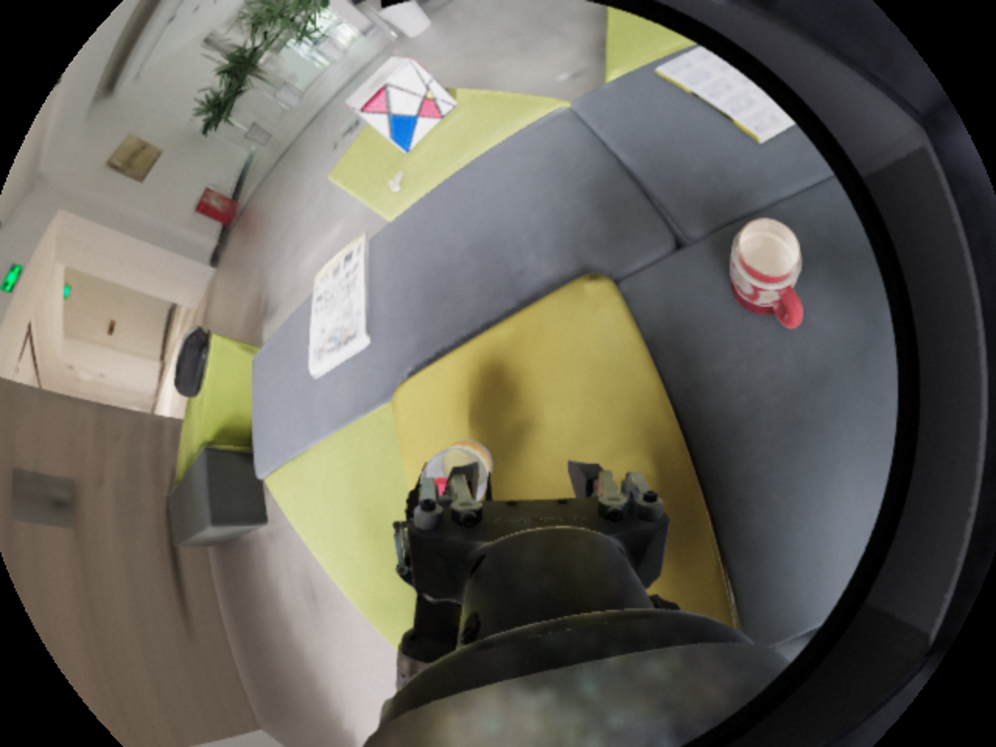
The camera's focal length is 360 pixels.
(1) How does the arm need to move the fingertips, in the gripper frame, to reach point x=749, y=234 in cm?
Solution: 29.0 cm to the right, 22.5 cm up and 12.8 cm forward, relative to the hand.
(2) how far point x=438, y=635 from gripper fingers
[cm]
Solution: 20.7 cm away.
(3) Does point x=792, y=280 sit on the left-hand side of the gripper in this picture? Answer yes or no.
Solution: No
(4) Along the gripper's pointing direction, how far is the fingertip plane from point x=792, y=280 in cm?
Solution: Point x=792, y=280 is 8.5 cm ahead.
